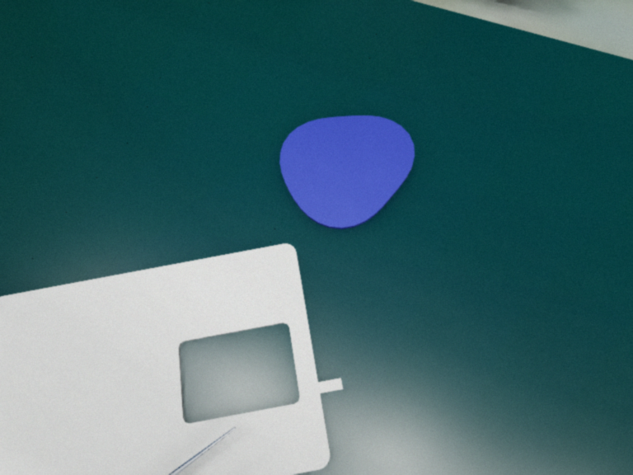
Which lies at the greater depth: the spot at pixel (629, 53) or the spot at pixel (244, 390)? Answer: The spot at pixel (629, 53)
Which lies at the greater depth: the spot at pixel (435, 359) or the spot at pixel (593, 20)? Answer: The spot at pixel (593, 20)
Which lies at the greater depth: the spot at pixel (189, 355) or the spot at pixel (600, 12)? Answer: The spot at pixel (600, 12)
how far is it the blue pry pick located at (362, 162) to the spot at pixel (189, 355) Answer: 2.7in
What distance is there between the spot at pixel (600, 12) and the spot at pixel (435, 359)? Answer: 4.8in
